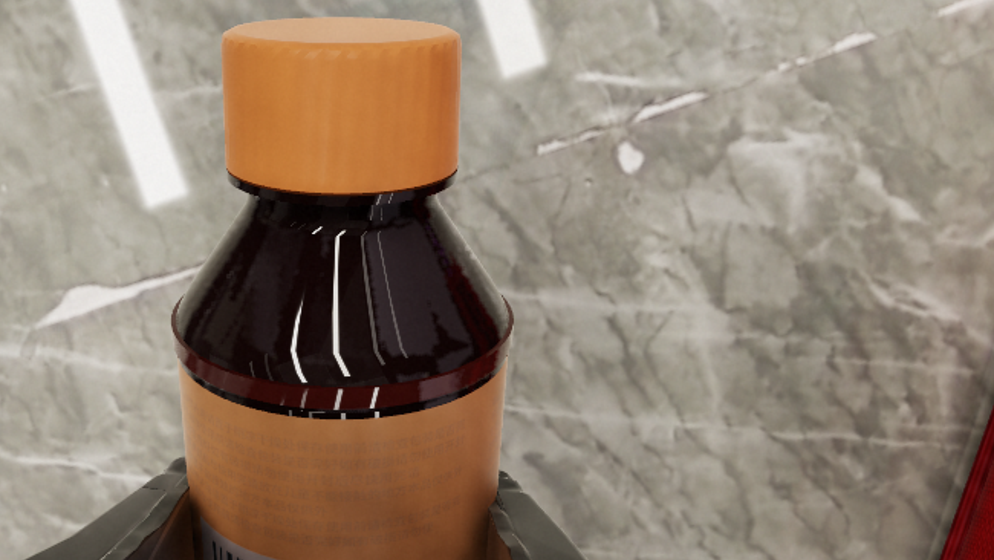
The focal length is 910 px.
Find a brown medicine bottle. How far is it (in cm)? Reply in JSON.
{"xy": [380, 456], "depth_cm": 10.4}
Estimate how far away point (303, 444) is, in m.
0.103
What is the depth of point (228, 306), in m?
0.106
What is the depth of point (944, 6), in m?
0.212
